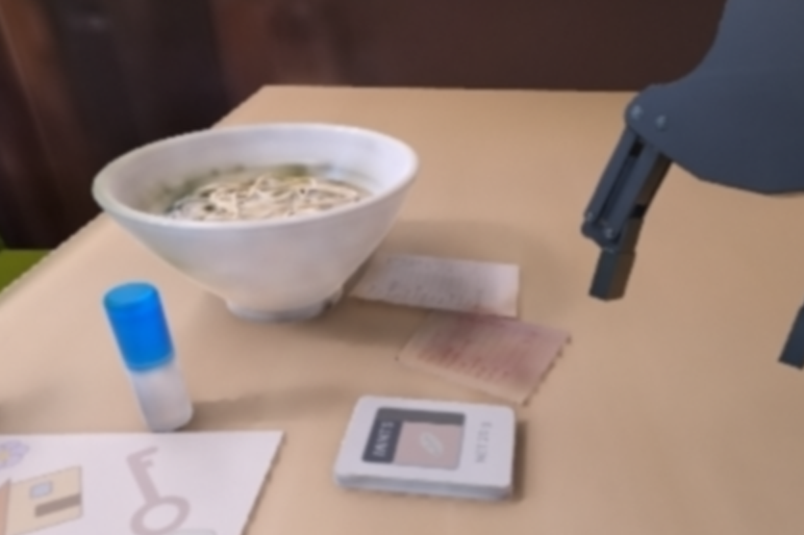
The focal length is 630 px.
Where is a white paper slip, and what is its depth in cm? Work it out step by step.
Pixel: (390, 271)
Endpoints: (364, 276), (518, 291)
Span in pixels = √((518 - 364)² + (291 - 276)²) = 155 px
True span ≈ 12.1 cm
Distance from the camera = focal length × true span / span in pixels = 630 × 12.1 / 155 = 49.2 cm
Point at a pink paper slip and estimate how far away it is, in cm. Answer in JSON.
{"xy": [492, 359], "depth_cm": 40.4}
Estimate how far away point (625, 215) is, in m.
0.238
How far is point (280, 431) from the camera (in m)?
0.345
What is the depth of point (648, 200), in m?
0.247
